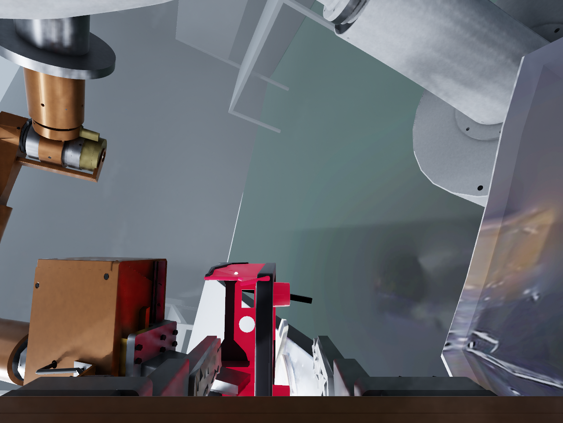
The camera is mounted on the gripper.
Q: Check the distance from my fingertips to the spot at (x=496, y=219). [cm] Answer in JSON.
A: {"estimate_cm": 25.7}
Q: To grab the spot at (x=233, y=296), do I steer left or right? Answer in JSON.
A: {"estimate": "left"}
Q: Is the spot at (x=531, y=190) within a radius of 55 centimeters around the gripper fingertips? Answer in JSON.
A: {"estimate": true}
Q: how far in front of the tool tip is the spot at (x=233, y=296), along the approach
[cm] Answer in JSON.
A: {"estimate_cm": 9.4}
